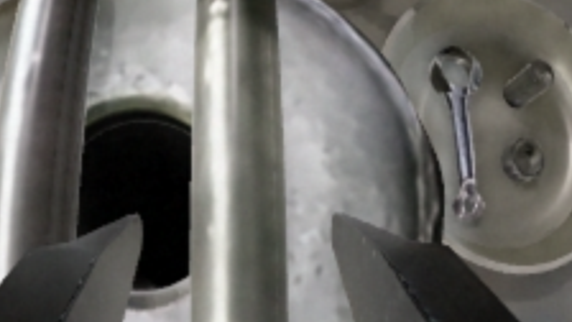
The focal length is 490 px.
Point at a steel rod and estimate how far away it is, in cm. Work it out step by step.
Location: (223, 292)
Edge pixels: (191, 217), (285, 217)
Apparent span = 285 - 191 = 94 px
True span ≈ 2.1 cm
Distance = focal length · true span / apparent span = 490 · 2.1 / 94 = 10.9 cm
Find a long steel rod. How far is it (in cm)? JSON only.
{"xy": [54, 44], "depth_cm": 12.0}
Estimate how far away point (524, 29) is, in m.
0.363
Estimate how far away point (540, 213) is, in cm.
32.9
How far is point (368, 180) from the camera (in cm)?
13.1
